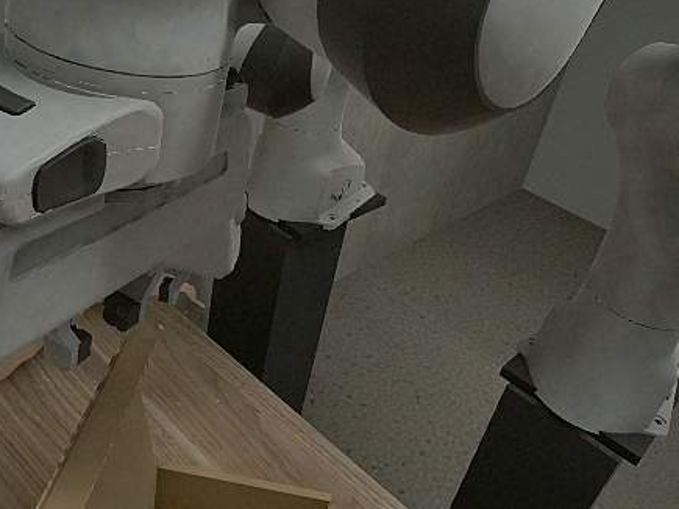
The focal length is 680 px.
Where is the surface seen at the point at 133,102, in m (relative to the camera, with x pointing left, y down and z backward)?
(0.075, -0.055, -0.243)

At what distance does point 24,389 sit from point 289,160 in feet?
1.513

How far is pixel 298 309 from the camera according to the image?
1.101 m

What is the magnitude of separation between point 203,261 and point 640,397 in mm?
492

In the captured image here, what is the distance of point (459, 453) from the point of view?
1.829 metres

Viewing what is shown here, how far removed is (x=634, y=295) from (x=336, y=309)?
1578mm

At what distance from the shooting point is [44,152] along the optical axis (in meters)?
0.220

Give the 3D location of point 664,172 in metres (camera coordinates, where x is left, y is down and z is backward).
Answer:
(-0.307, -0.078, -0.656)

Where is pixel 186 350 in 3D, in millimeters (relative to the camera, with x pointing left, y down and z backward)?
(168, 105, -743)

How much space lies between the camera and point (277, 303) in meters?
1.038

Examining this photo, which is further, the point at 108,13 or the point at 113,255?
the point at 113,255

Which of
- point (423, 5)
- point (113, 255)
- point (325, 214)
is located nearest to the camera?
point (423, 5)

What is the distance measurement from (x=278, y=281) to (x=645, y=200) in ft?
1.732

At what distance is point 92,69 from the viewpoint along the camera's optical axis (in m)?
0.236

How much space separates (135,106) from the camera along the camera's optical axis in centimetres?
24.2

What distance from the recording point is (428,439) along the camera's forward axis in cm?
184.7

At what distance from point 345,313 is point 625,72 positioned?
63.61 inches

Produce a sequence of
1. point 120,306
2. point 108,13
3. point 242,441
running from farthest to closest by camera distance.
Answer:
point 242,441 > point 120,306 > point 108,13

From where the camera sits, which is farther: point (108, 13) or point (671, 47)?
point (671, 47)

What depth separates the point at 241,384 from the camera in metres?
0.718

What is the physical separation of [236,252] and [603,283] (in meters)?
0.386

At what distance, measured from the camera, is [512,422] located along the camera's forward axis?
0.816 meters

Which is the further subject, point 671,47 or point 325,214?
point 325,214
